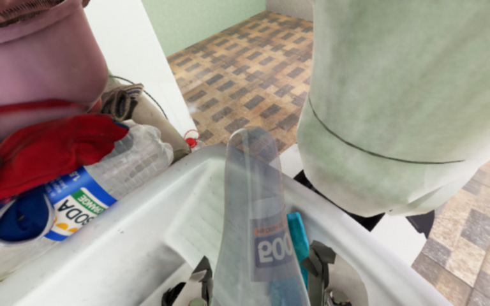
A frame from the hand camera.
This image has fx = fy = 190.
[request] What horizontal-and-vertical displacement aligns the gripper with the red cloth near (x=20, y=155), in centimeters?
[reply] left by 26.1 / up by 7.7
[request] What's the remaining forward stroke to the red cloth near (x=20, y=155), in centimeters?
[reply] 7.6
